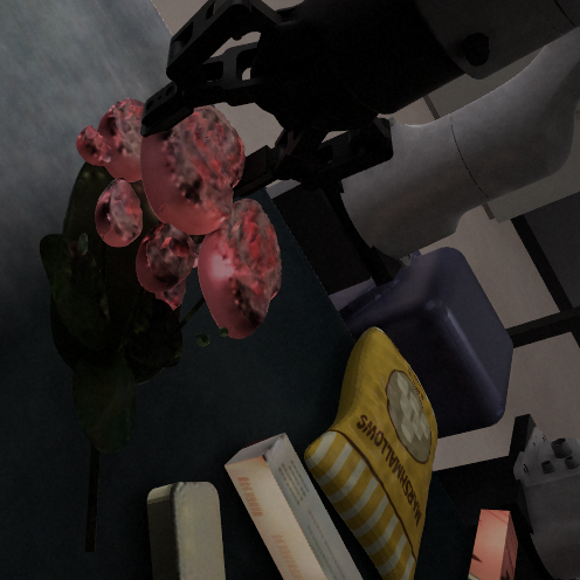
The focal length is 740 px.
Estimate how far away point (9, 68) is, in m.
0.534
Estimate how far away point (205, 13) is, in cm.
36.8
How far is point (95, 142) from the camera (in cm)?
44.1
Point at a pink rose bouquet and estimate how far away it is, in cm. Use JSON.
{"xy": [132, 200], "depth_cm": 41.1}
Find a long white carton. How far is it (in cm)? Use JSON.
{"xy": [294, 509], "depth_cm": 54.1}
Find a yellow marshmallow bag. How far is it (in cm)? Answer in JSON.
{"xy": [364, 458], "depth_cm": 65.3}
